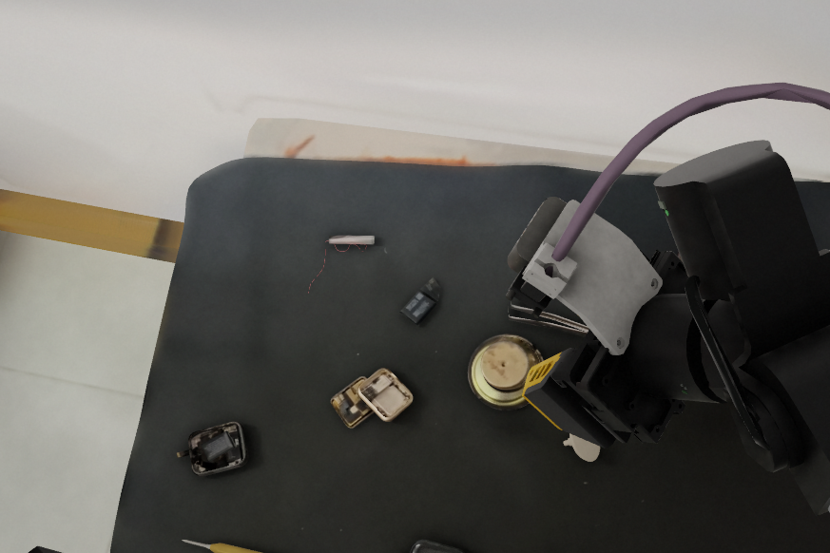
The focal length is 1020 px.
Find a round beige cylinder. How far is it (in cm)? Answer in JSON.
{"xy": [503, 391], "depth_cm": 84.4}
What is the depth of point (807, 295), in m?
0.450
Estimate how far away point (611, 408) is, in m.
0.545
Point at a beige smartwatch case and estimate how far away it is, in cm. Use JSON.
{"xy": [383, 387], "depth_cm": 86.0}
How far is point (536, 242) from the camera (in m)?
0.546
